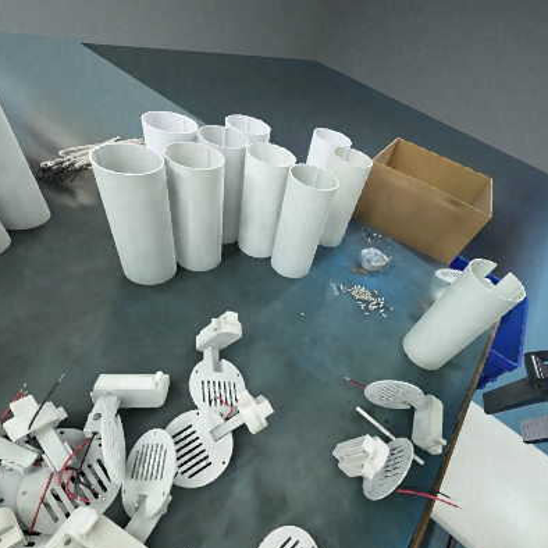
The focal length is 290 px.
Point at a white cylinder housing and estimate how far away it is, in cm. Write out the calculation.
Location: (150, 244)
Opposite edges: (108, 221), (168, 203)
Apparent span = √((168 − 108)² + (221 − 203)²) = 63 px
Actual span ≈ 8.5 cm
Distance = focal length × actual span / apparent span = 290 × 8.5 / 63 = 39.1 cm
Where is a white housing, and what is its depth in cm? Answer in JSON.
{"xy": [470, 317], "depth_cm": 42.0}
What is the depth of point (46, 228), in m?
0.51
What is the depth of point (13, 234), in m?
0.49
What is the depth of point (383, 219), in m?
0.80
